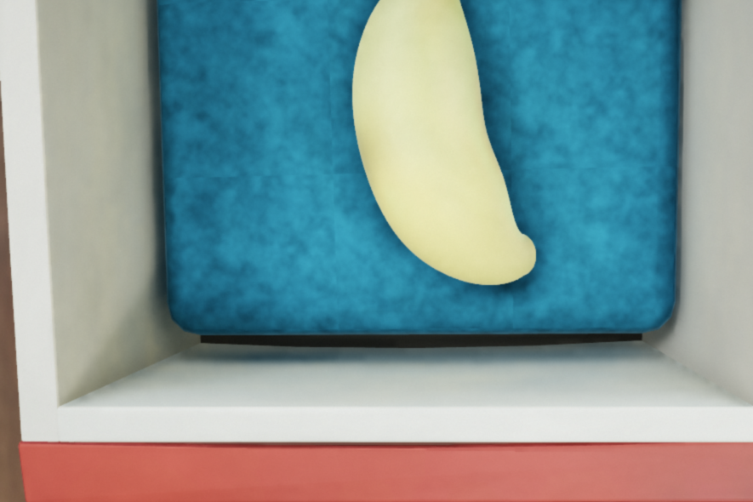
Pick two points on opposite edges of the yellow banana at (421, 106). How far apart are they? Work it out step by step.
Physical size ≈ 2.2 cm
Edges: (354, 120), (480, 95)
Apparent size = √((480 − 354)² + (120 − 95)²) = 128 px
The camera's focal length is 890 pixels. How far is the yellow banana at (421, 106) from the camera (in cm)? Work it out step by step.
Depth = focal length × physical size / apparent size = 890 × 2.2 / 128 = 15.3 cm
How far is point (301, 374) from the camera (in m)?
0.17
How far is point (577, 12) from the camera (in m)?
0.17
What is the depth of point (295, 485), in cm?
13.3
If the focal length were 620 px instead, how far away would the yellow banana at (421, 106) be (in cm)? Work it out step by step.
Depth = focal length × physical size / apparent size = 620 × 2.2 / 128 = 10.7 cm
